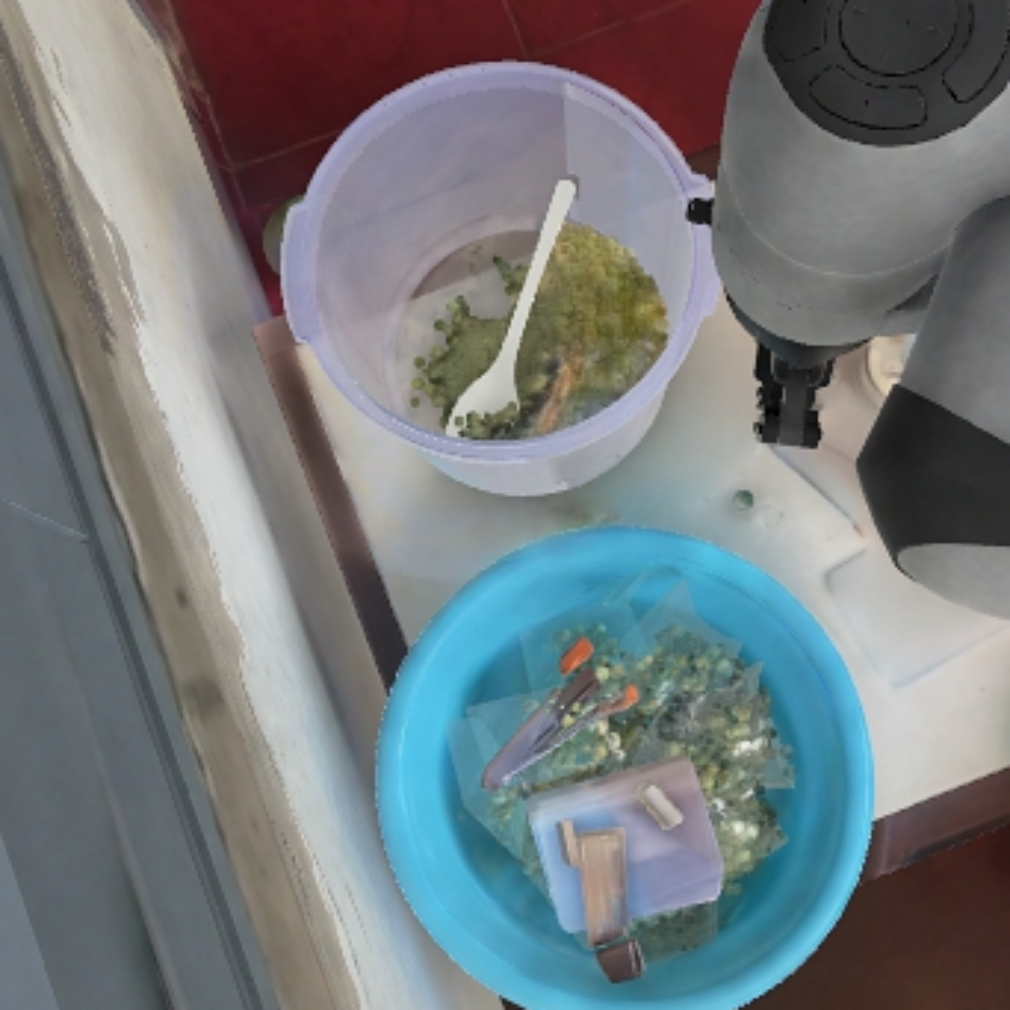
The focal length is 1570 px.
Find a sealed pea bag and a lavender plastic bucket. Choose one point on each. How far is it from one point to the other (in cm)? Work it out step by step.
Sealed pea bag: pixel (754, 828), depth ≈ 81.3 cm
Lavender plastic bucket: pixel (453, 143), depth ≈ 82.6 cm
Offset across the image ≈ 39.2 cm
Depth offset = 82.6 - 81.3 = 1.3 cm
Total distance = √(offset across the image² + depth offset²) = √(39.2² + 1.3²) = 39.2 cm
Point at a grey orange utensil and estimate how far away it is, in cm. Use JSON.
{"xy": [509, 766], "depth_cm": 81.9}
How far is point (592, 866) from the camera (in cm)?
79.5
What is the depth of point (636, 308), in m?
0.893
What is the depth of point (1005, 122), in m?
0.428
